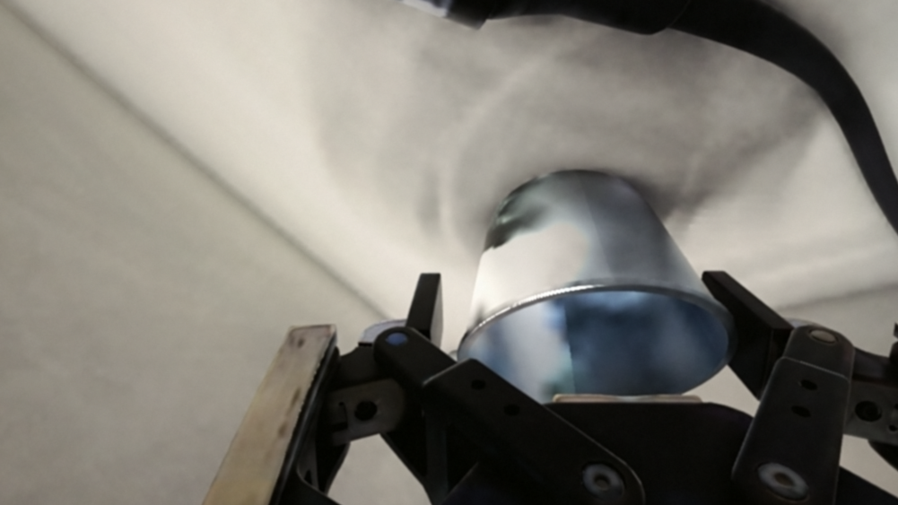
* **sensor-to-surface at (811, 193) distance:** 16.2 cm
* **the surface at (458, 257) camera range:** 19.3 cm
* **horizontal and vertical fingertip correction for the surface at (811, 193):** right: 8.7 cm and up: 3.2 cm
